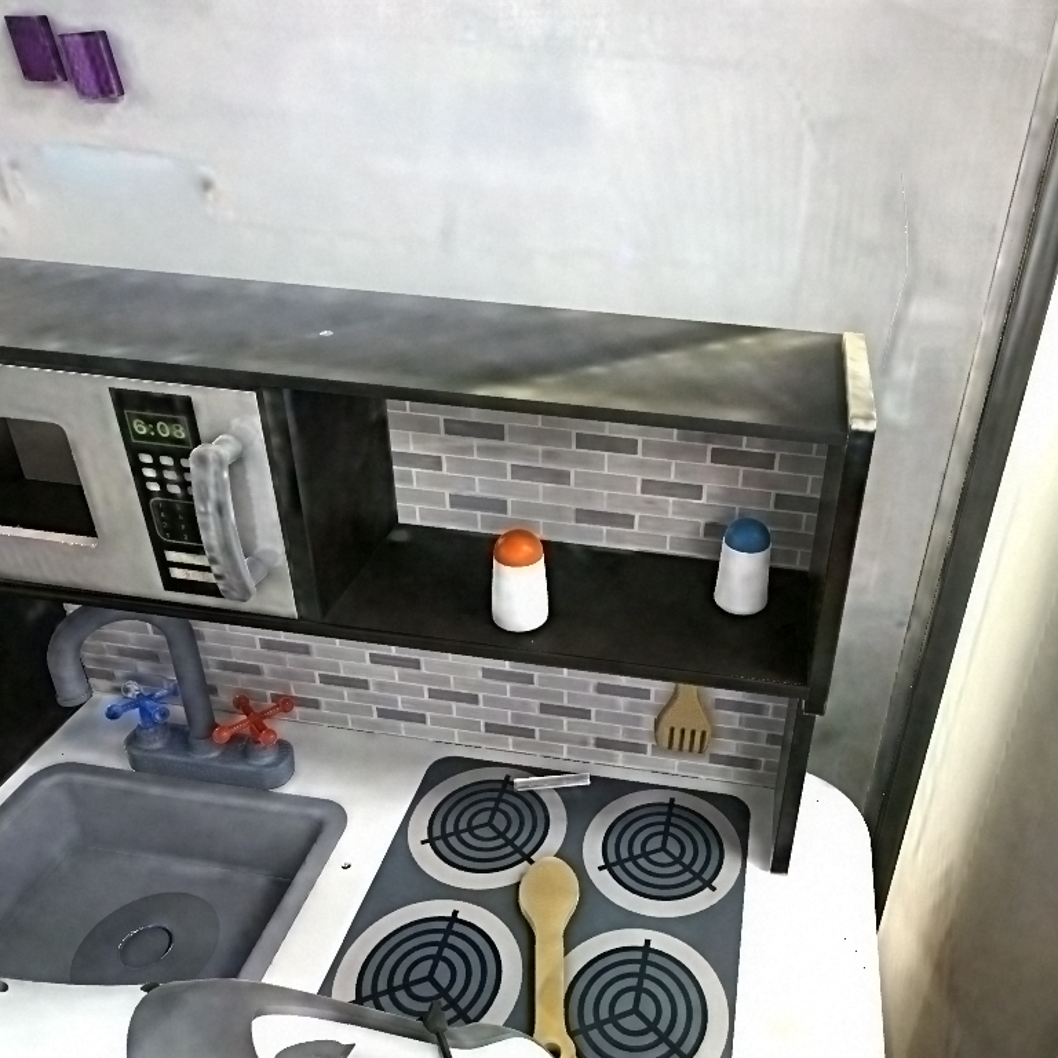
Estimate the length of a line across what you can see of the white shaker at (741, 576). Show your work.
Physical span ≈ 6.2 cm
Edge pixels: (739, 614), (746, 518)
Apparent span = √((746 − 739)² + (614 − 518)²) = 96 px
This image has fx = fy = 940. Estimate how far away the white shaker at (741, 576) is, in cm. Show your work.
Distance from the camera = focal length × physical span ÷ apparent span = 940 × 6.2 ÷ 96 = 60.7 cm
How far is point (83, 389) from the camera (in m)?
0.51
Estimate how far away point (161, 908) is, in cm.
70.8
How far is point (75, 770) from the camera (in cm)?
72.9
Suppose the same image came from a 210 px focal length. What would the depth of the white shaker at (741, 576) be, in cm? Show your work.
Distance from the camera = focal length × physical span ÷ apparent span = 210 × 6.2 ÷ 96 = 13.6 cm
